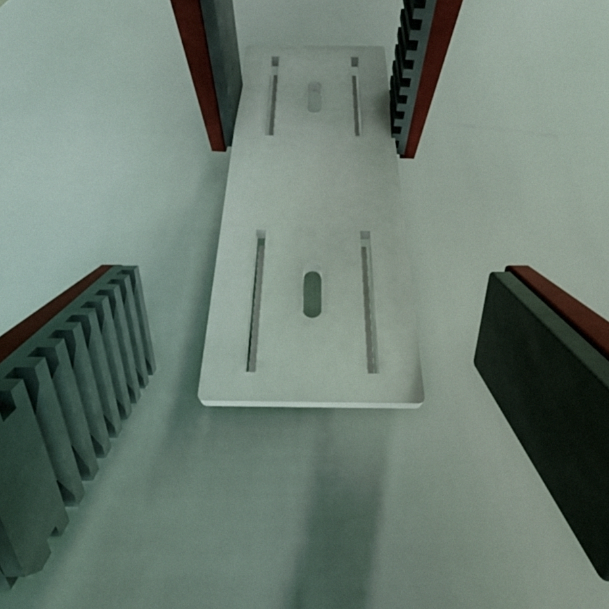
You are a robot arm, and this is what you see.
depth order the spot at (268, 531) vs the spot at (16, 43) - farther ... the spot at (16, 43)
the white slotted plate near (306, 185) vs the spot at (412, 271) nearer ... the white slotted plate near (306, 185)
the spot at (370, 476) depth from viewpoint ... 106mm
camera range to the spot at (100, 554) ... 98mm
